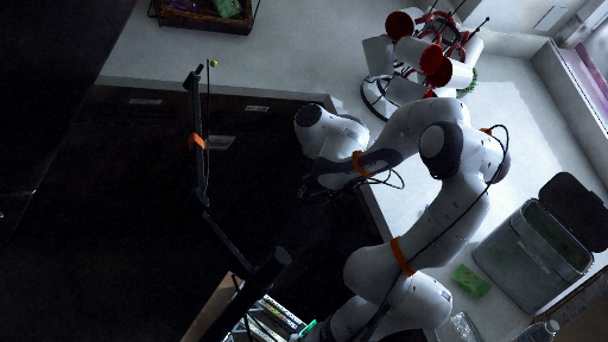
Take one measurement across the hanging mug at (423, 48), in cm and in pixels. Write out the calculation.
Actual span ≈ 12.5 cm
Opposite edges: (402, 36), (441, 59)
Span in the image = √((441 - 402)² + (59 - 36)²) = 45 px
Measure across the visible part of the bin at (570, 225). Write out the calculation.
Actual span ≈ 36.0 cm
Opposite edges: (500, 287), (599, 198)
Span in the image = √((599 - 500)² + (287 - 198)²) = 133 px
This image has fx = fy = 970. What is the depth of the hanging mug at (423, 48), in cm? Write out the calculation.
Depth = focal length · actual span / span in the image = 970 · 12.5 / 45 = 269.4 cm
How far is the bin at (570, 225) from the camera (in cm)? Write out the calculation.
Depth = focal length · actual span / span in the image = 970 · 36.0 / 133 = 262.6 cm
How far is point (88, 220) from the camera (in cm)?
296.1
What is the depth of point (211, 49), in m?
2.686
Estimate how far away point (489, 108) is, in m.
3.224
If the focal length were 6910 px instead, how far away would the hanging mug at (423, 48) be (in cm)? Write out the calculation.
Depth = focal length · actual span / span in the image = 6910 · 12.5 / 45 = 1919.4 cm
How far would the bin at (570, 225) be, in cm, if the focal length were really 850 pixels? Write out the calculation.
Depth = focal length · actual span / span in the image = 850 · 36.0 / 133 = 230.1 cm
